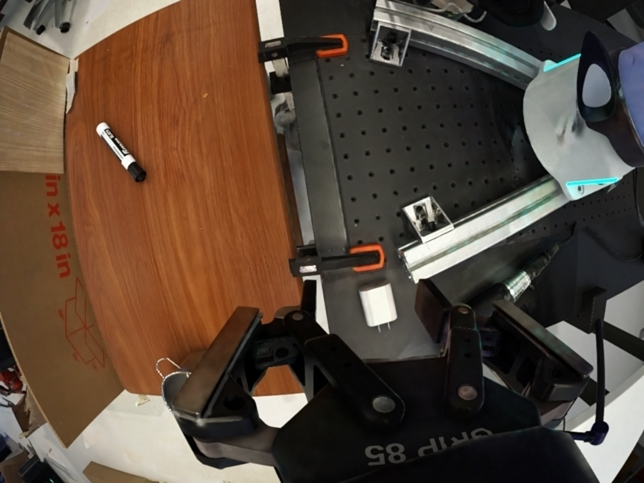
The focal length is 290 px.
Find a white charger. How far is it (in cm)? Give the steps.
Position in the image: (378, 306)
Endpoints: (373, 283), (383, 323)
Size in the image = √((383 − 373)² + (323 − 283)²) = 41 px
Physical size ≈ 5.1 cm
Depth = focal length × physical size ÷ size in the image = 290 × 5.1 ÷ 41 = 36.1 cm
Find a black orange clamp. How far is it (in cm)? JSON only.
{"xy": [338, 47], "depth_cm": 29.4}
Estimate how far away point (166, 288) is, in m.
0.34
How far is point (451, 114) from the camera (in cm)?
31.2
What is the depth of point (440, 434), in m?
0.06
